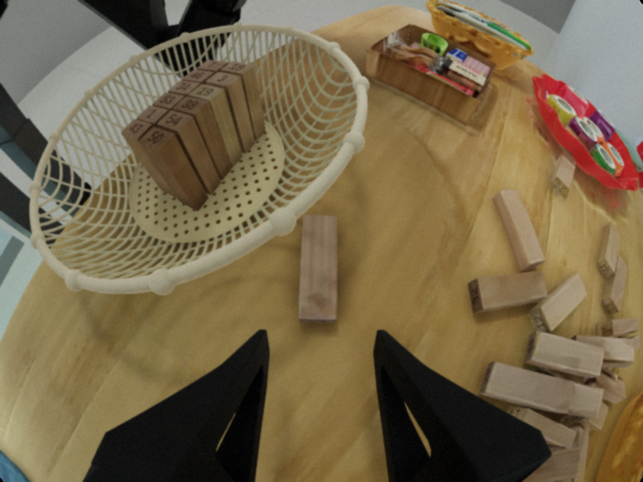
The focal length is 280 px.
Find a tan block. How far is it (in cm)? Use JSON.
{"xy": [321, 287], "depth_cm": 15.5}
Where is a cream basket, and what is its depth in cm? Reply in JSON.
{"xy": [214, 220], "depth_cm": 18.2}
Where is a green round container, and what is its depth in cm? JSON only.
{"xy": [430, 38], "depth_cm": 28.4}
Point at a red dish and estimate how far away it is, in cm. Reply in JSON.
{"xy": [578, 152], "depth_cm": 21.0}
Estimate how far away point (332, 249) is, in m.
0.17
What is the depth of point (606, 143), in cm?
21.9
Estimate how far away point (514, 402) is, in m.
0.12
